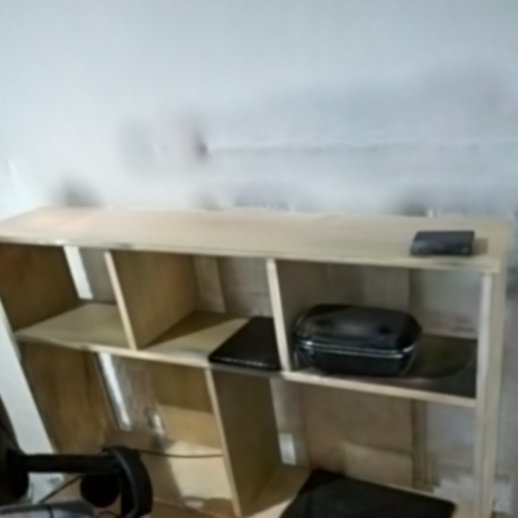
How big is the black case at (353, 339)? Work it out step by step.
Physical size ≈ 25.4 cm
Edge pixels: (291, 334), (417, 346)
Size in pixels = √((417 − 291)² + (346 − 334)²) = 127 px
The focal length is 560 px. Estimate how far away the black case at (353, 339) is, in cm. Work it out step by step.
Depth = focal length × physical size / size in pixels = 560 × 25.4 / 127 = 112.0 cm
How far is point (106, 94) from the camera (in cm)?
135.6
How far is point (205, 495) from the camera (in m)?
1.533
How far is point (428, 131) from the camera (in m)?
1.121
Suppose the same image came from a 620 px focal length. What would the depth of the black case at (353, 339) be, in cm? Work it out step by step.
Depth = focal length × physical size / size in pixels = 620 × 25.4 / 127 = 124.0 cm
